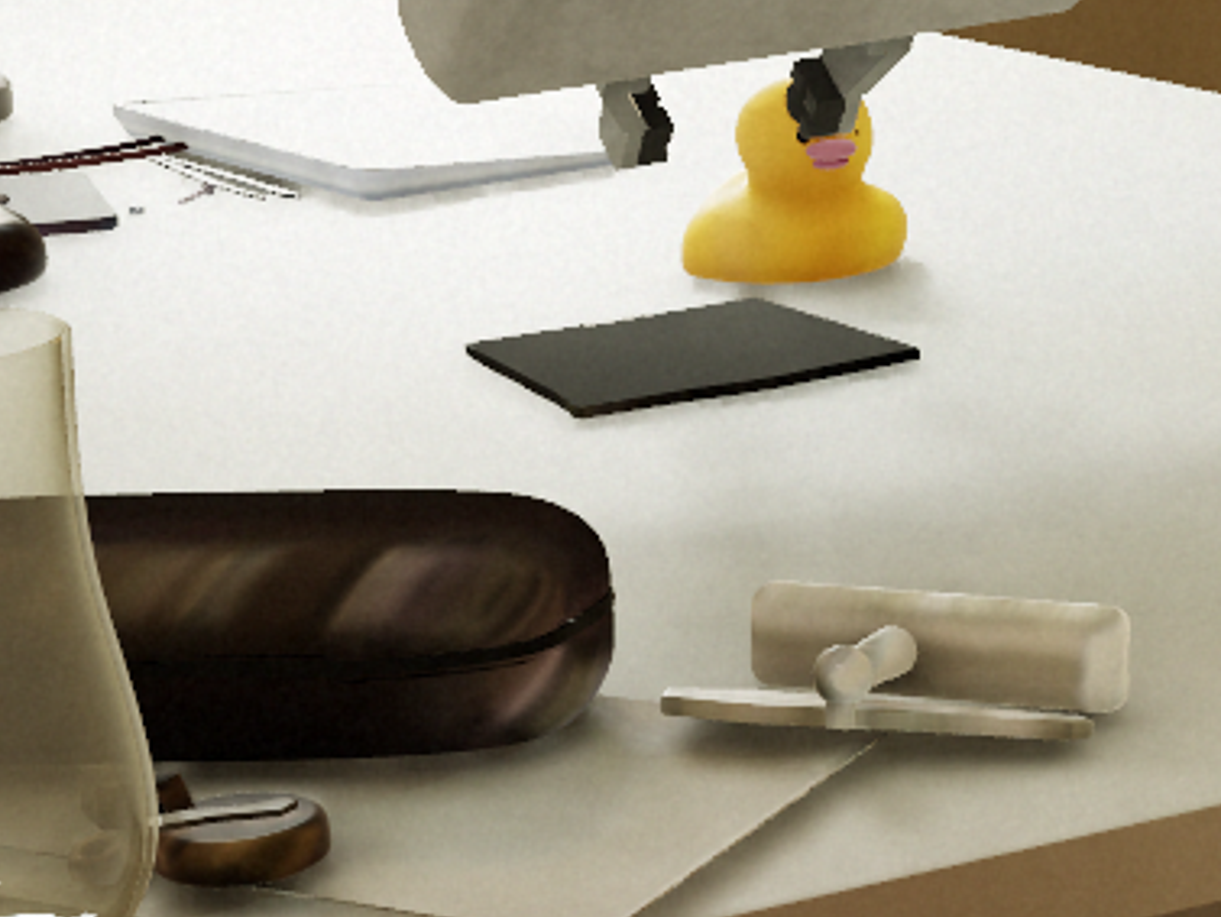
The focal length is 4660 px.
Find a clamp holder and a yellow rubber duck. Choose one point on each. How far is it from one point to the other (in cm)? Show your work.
Clamp holder: at (889, 646), depth ~ 95.5 cm
Yellow rubber duck: at (772, 238), depth ~ 142.3 cm
Gap in the image plane ~ 11.4 cm
Depth gap = 142.3 - 95.5 = 46.8 cm
Distance = sqrt(gap in the image plane**2 + depth gap**2) = sqrt(11.4**2 + 46.8**2) = 48.2 cm
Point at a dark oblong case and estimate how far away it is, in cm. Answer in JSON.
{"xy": [455, 639], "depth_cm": 92.9}
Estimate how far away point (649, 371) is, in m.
1.296
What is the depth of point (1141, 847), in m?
0.904
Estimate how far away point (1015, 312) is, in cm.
137.8
